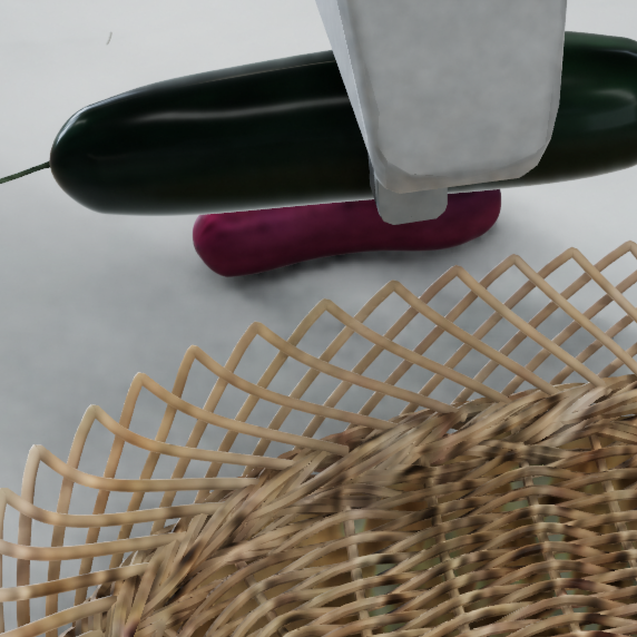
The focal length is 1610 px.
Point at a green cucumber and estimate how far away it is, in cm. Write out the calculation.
Position in the image: (260, 153)
Edges: (165, 80), (177, 215)
Size in pixels = √((177 - 165)² + (215 - 80)²) = 136 px
Physical size ≈ 3.5 cm
Depth = focal length · physical size / size in pixels = 1610 · 3.5 / 136 = 41.4 cm
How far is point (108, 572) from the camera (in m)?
0.408
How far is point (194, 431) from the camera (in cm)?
43.8
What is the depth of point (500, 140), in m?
0.327
